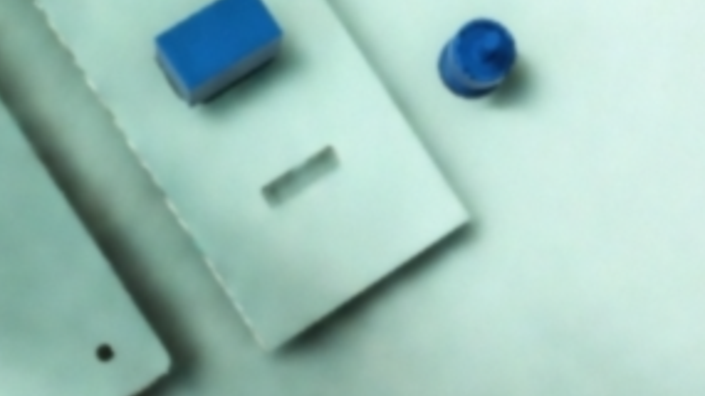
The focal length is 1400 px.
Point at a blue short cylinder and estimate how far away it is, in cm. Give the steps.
Position in the image: (478, 53)
Edges: (455, 36), (501, 82)
Size in pixels = sqrt((501 - 455)^2 + (82 - 36)^2) = 65 px
Actual size: about 1.3 cm
Depth = focal length * actual size / size in pixels = 1400 * 1.3 / 65 = 28.0 cm
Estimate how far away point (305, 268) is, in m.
0.276
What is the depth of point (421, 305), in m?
0.287
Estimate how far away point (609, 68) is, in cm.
29.8
